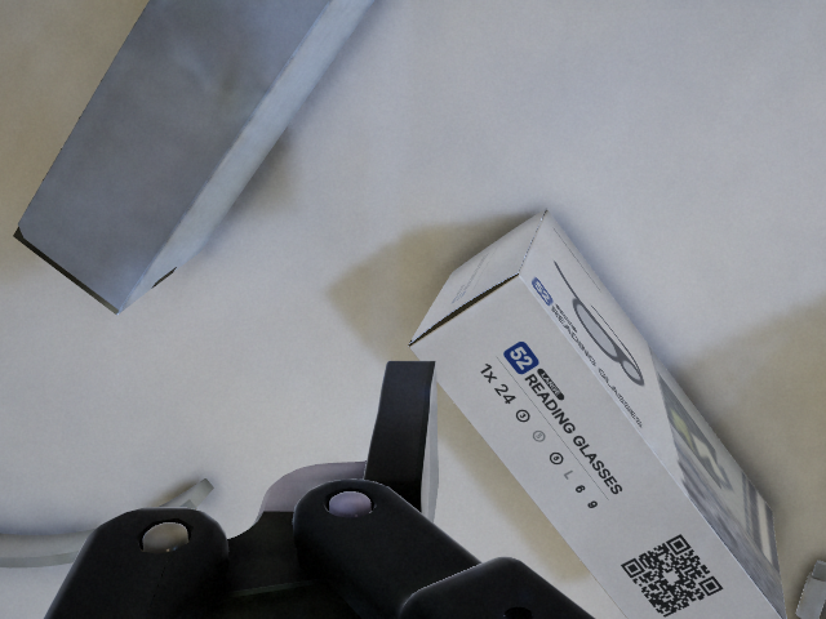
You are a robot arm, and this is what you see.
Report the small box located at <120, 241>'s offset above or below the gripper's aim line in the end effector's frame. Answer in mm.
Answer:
down by 55
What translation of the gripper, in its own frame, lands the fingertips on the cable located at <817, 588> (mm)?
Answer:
right by 112 / down by 225 / forward by 253
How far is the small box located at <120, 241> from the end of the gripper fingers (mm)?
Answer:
297
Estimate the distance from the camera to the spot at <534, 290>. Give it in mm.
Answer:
386
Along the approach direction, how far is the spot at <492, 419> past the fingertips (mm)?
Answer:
206
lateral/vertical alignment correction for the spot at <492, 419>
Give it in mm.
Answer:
left by 34 / down by 115
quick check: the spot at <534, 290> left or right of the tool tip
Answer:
left
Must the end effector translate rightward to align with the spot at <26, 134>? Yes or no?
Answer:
no
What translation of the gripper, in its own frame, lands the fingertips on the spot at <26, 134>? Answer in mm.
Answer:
left by 246 / down by 35 / forward by 325
